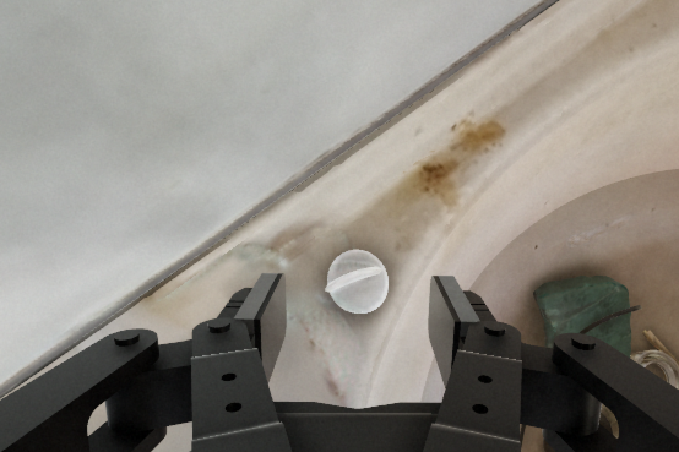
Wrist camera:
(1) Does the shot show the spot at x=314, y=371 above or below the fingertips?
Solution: below
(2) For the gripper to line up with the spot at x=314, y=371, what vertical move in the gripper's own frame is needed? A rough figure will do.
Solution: down by 0.04 m
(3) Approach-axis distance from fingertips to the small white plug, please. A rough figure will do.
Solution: approximately 0.03 m
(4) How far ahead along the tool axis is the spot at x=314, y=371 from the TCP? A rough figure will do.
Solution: approximately 0.03 m
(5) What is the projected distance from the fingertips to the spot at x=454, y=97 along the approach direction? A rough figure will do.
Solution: approximately 0.06 m
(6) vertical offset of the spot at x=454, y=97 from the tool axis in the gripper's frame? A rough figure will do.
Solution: up by 0.07 m
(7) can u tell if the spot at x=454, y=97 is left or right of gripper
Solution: right
